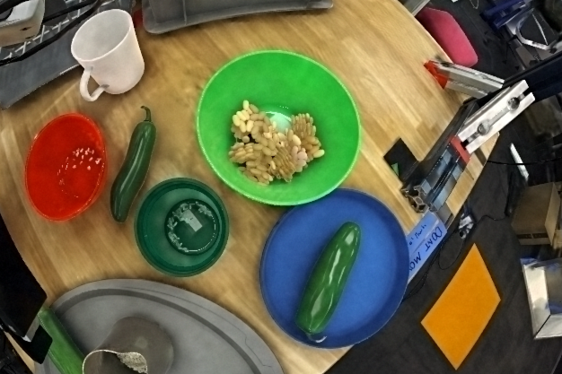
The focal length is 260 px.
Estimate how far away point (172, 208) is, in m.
0.248
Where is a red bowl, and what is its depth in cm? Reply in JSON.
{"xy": [72, 158], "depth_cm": 21.9}
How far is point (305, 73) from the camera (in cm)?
25.9
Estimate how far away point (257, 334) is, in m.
0.242
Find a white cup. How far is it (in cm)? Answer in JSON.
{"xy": [122, 63], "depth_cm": 20.4}
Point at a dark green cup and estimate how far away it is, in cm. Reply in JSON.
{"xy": [180, 213], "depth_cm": 24.9}
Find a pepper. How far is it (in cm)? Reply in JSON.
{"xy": [322, 291], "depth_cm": 24.0}
